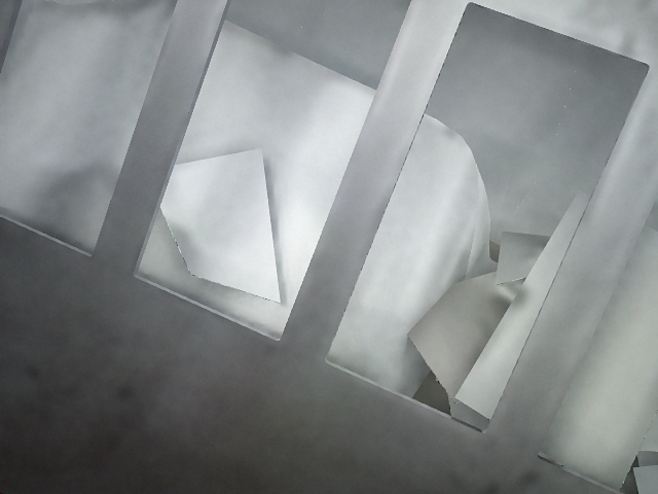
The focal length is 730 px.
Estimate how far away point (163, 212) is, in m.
0.192
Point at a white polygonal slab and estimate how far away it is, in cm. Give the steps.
Position in the image: (236, 211)
Edges: (208, 158), (224, 285)
Span in pixels = sqrt((224 - 208)^2 + (285 - 158)^2) = 128 px
Real span ≈ 3.5 cm
Depth = focal length * real span / span in pixels = 730 * 3.5 / 128 = 20.0 cm
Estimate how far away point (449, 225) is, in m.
0.201
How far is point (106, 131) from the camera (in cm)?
21.1
